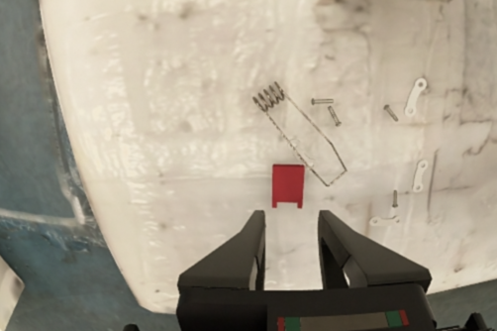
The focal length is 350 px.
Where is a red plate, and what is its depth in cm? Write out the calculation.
Location: (281, 174)
Edge pixels: (272, 185), (303, 186)
Size in the image = √((303 - 272)² + (186 - 185)²) = 31 px
Actual size ≈ 1.7 cm
Depth = focal length · actual size / size in the image = 350 · 1.7 / 31 = 19.2 cm
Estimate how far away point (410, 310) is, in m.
0.081
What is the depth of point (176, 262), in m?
0.223
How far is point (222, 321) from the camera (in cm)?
8.9
